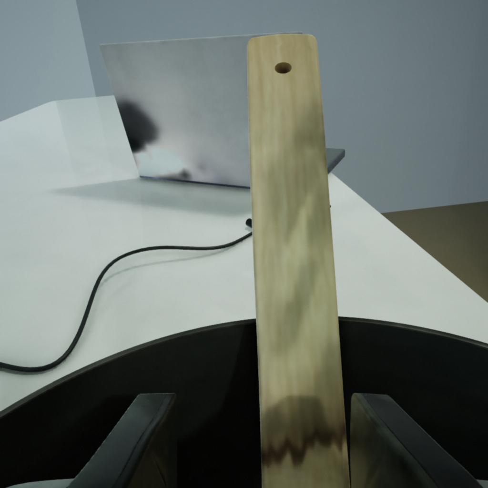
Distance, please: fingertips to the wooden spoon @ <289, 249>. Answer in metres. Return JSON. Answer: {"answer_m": 0.051}
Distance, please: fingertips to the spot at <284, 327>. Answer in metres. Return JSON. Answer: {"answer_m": 0.031}
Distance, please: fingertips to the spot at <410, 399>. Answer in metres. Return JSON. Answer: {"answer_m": 0.051}
